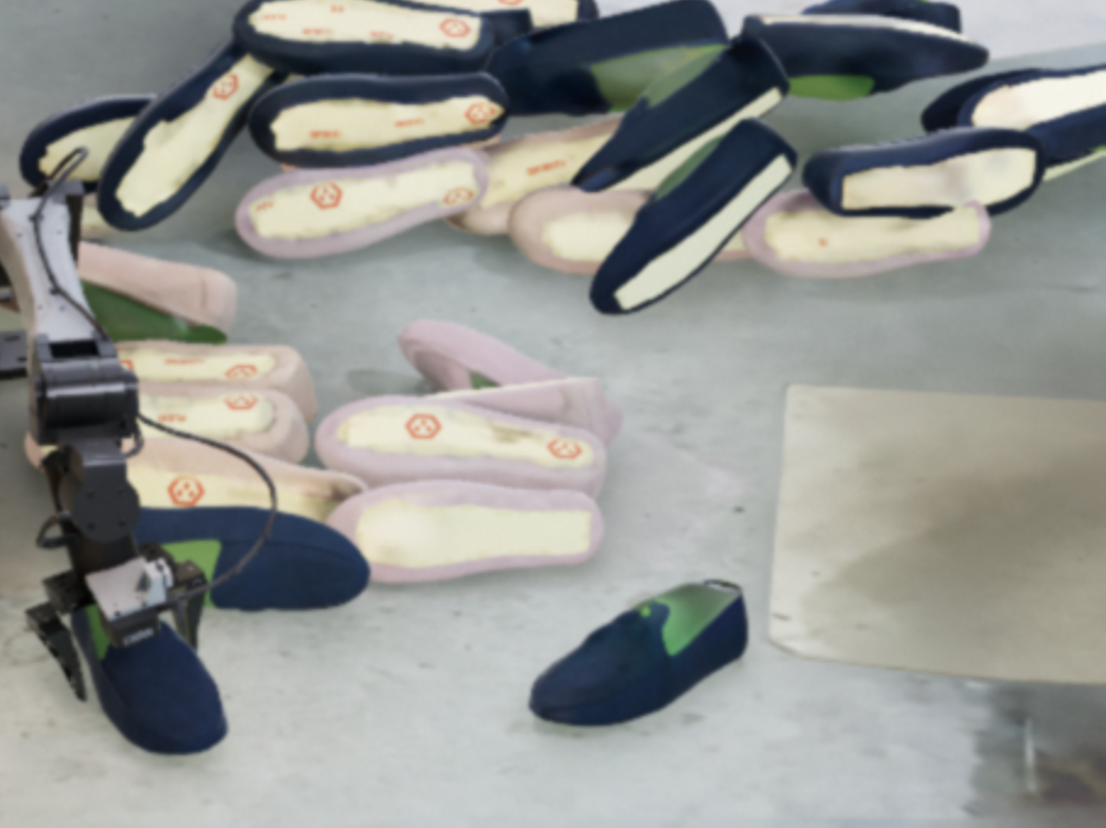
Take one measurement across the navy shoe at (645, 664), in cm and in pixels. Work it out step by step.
Real size ≈ 8.7 cm
Endpoints: (615, 616), (670, 703)
Size in the image = √((670 - 615)² + (703 - 616)²) = 103 px
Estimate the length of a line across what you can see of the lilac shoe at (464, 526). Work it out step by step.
Real size ≈ 8.1 cm
Endpoints: (464, 482), (464, 574)
Size in the image = 574 - 482 = 92 px
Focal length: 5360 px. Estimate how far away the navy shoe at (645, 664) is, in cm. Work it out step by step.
Depth = focal length · real size / size in the image = 5360 · 8.7 / 103 = 452.7 cm
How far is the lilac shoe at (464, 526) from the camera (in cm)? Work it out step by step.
Depth = focal length · real size / size in the image = 5360 · 8.1 / 92 = 471.9 cm
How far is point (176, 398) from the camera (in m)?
4.763
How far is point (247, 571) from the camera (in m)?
4.576
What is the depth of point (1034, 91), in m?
5.275
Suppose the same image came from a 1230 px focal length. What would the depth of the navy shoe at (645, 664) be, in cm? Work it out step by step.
Depth = focal length · real size / size in the image = 1230 · 8.7 / 103 = 103.9 cm
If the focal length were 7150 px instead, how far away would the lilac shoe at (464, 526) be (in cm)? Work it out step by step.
Depth = focal length · real size / size in the image = 7150 · 8.1 / 92 = 629.5 cm
